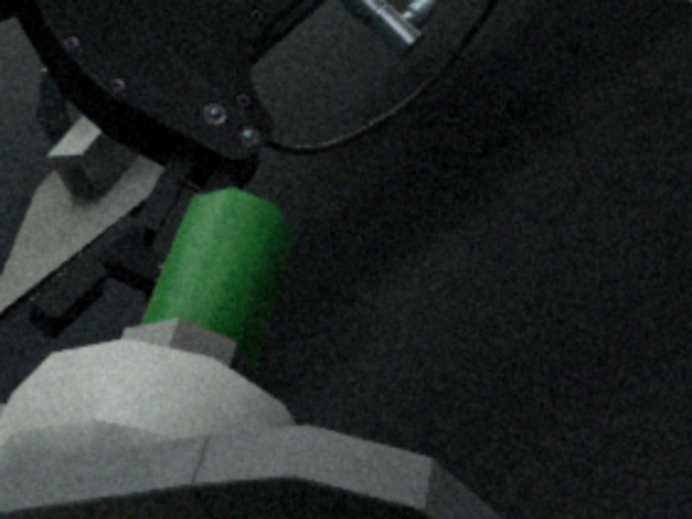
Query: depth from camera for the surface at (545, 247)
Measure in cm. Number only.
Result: 38.1
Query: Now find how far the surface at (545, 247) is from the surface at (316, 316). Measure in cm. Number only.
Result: 6.8
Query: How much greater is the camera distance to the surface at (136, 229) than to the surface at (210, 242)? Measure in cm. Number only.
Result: 10.8
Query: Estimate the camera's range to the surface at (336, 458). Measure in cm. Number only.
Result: 15.2
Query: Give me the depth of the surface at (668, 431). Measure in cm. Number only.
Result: 31.4
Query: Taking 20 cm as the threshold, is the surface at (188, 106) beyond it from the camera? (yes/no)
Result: yes
